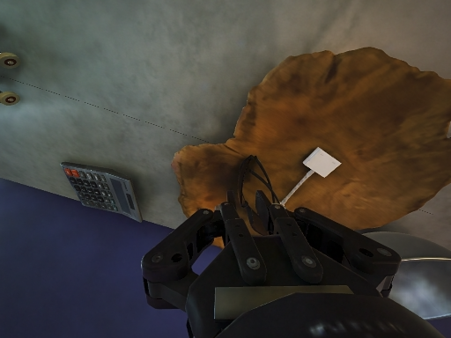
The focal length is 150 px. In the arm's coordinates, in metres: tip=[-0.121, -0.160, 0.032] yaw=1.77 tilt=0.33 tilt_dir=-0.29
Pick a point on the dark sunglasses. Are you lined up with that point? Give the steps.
Dark sunglasses: pixel (243, 168)
Where the gripper would land: (244, 173)
Offset right in the picture ≈ -0.004 m
Offset up in the picture ≈ 0.022 m
Picture right, in the arm's axes = (cos(yaw), sin(yaw)) = (cos(1.77), sin(1.77)) = (-0.198, 0.980)
Picture up, in the arm's axes = (-sin(yaw), cos(yaw)) = (-0.980, -0.198)
Move = offset right × picture right + offset up × picture up = -0.004 × (-0.198, 0.980) + 0.022 × (-0.980, -0.198) = (-0.021, -0.008) m
Goal = tip + move = (-0.121, -0.160) + (-0.021, -0.008) = (-0.142, -0.168) m
Distance to move = √((-0.021)² + (-0.008)²) = 0.022 m
Lined up (within 0.02 m)? 0.022 ≥ 0.02, so no
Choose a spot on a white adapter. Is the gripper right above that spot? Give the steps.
White adapter: pixel (317, 158)
Where the gripper would land: (244, 173)
Offset right in the picture ≈ 0.088 m
Offset up in the picture ≈ 0.032 m
Picture right, in the arm's axes = (cos(yaw), sin(yaw)) = (cos(1.77), sin(1.77)) = (-0.198, 0.980)
Picture up, in the arm's axes = (-sin(yaw), cos(yaw)) = (-0.980, -0.198)
Move = offset right × picture right + offset up × picture up = 0.088 × (-0.198, 0.980) + 0.032 × (-0.980, -0.198) = (-0.049, 0.080) m
Goal = tip + move = (-0.121, -0.160) + (-0.049, 0.080) = (-0.170, -0.080) m
Distance to move = √((-0.049)² + 0.080²) = 0.094 m
Lined up (within 0.02 m)? 0.094 ≥ 0.02, so no
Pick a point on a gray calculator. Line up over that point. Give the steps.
Gray calculator: pixel (105, 185)
Where the gripper would land: (244, 173)
Offset right in the picture ≈ -0.240 m
Offset up in the picture ≈ -0.046 m
Picture right, in the arm's axes = (cos(yaw), sin(yaw)) = (cos(1.77), sin(1.77)) = (-0.198, 0.980)
Picture up, in the arm's axes = (-sin(yaw), cos(yaw)) = (-0.980, -0.198)
Move = offset right × picture right + offset up × picture up = -0.240 × (-0.198, 0.980) + (-0.046) × (-0.980, -0.198) = (0.093, -0.226) m
Goal = tip + move = (-0.121, -0.160) + (0.093, -0.226) = (-0.028, -0.386) m
Distance to move = √(0.093² + (-0.226)²) = 0.244 m
Lined up before the move (within 0.02 m)? 0.244 ≥ 0.02, so no
